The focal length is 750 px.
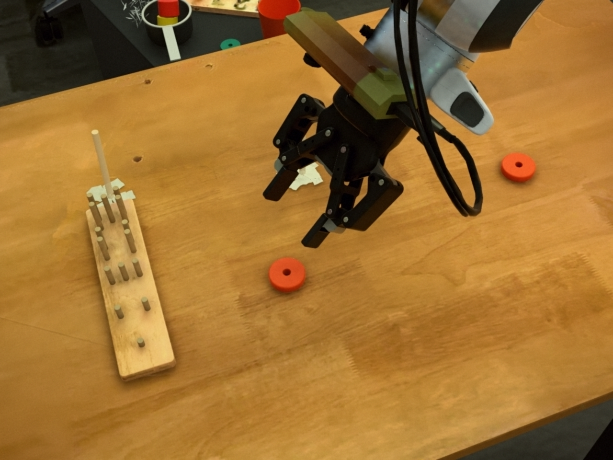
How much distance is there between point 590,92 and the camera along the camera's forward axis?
92.9 cm

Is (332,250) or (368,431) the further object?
(332,250)

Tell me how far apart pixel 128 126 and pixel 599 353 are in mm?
585

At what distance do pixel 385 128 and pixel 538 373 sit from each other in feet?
0.885

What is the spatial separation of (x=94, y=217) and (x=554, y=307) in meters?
0.474

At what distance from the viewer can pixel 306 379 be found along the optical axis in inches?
27.69

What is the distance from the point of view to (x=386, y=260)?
2.569ft

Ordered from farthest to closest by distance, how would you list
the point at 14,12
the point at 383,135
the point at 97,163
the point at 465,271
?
the point at 14,12 → the point at 97,163 → the point at 465,271 → the point at 383,135

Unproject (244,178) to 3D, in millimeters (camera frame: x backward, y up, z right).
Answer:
(-858, 59, -71)

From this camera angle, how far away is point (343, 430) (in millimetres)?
672

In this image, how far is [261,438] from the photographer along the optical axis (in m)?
0.670

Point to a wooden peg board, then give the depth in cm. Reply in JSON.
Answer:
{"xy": [140, 294], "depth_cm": 75.1}

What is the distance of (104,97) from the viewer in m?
0.947

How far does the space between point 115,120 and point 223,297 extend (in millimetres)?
297

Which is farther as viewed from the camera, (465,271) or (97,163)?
(97,163)

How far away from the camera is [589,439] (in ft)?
4.462

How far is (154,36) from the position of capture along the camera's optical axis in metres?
1.355

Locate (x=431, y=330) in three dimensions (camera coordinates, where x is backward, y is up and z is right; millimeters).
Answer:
(-732, -97, 121)
